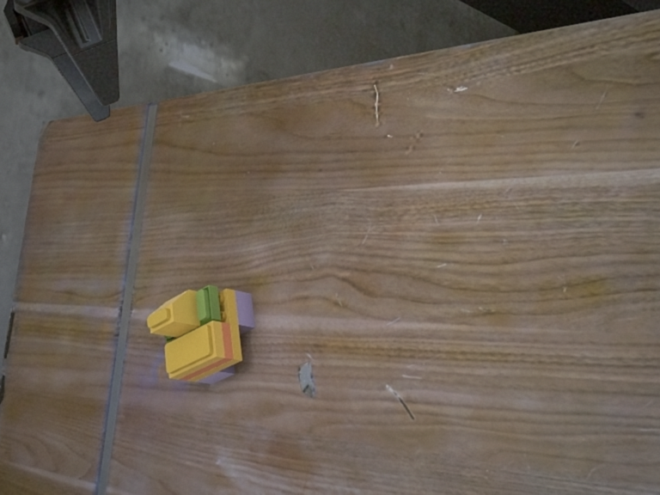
distance camera the spot at pixel (43, 369)
Reply in plain English.
=> The range from the camera to the spot at pixel (43, 369) is 119.4 cm.
Which of the spot at pixel (214, 82) or the spot at pixel (22, 40) is the shorter distance from the camera? Reply in plain English.
=> Comparing the spot at pixel (214, 82) with the spot at pixel (22, 40), the nearer to the camera is the spot at pixel (22, 40).
Along the viewing direction, how far away is the spot at pixel (157, 349)? Reply in plain English.
=> Seen from the camera, the spot at pixel (157, 349) lies at a depth of 105.5 cm.
